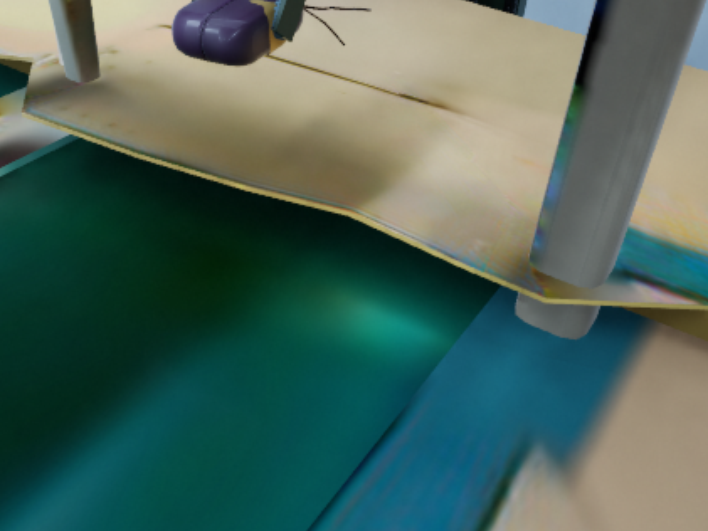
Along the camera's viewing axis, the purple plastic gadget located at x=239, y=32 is 58cm out.
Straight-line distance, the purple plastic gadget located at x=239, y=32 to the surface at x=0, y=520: 35cm.
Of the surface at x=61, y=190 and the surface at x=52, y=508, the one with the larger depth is the surface at x=61, y=190.
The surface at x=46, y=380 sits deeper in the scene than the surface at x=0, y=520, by 8cm.
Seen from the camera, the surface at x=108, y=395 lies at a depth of 51cm.
